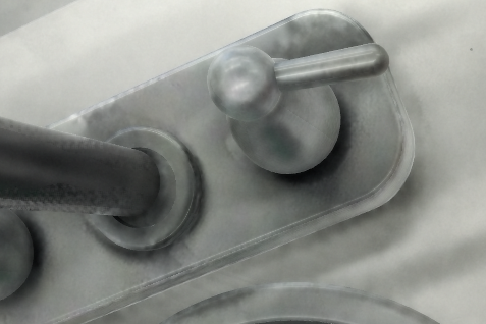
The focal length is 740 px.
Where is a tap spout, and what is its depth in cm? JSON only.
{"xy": [83, 169], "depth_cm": 17.2}
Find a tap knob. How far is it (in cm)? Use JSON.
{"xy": [283, 124], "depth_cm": 17.6}
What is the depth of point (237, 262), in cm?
22.6
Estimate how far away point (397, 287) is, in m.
0.217
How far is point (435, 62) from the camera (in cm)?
21.7
